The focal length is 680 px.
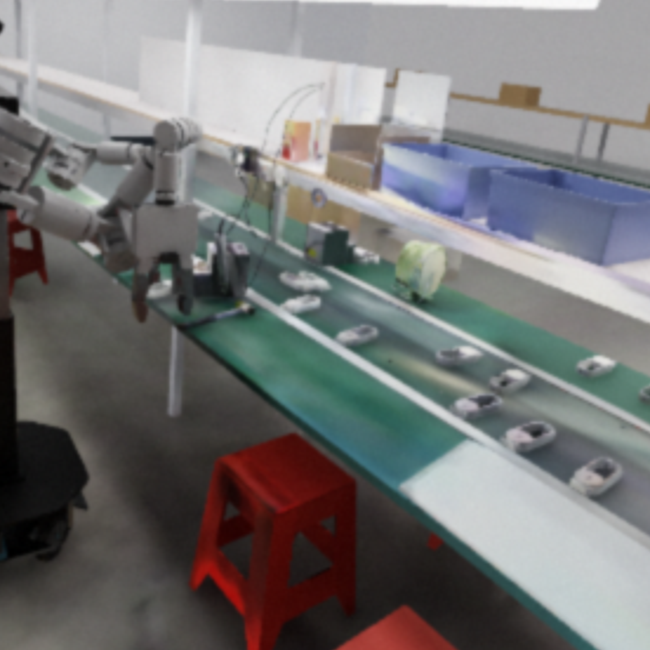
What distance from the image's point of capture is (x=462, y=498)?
55.53 inches

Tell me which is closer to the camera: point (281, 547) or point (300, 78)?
point (281, 547)

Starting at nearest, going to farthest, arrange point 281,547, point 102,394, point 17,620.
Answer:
point 281,547 → point 17,620 → point 102,394

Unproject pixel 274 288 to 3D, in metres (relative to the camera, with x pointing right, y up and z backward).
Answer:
(-0.184, 0.138, -2.445)

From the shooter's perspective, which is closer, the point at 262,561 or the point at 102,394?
the point at 262,561

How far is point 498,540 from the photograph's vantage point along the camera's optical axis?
130.4 cm

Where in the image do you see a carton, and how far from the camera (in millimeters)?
(352, 163), 1903 millimeters

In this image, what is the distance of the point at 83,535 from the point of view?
89.40 inches

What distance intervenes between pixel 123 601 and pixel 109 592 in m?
0.058

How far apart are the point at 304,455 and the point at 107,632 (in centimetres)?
71.6

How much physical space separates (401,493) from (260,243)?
1735mm

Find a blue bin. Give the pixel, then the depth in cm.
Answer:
(589, 206), 137.1 cm

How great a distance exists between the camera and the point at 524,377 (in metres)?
1.934

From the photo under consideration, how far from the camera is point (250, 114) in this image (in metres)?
2.596

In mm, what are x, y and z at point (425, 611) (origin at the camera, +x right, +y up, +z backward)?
(302, -859, -2157)

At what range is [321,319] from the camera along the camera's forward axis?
2230 mm

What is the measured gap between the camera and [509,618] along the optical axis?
2.173 meters

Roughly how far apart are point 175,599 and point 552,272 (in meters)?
1.445

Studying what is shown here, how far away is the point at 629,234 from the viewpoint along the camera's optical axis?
1394 millimetres
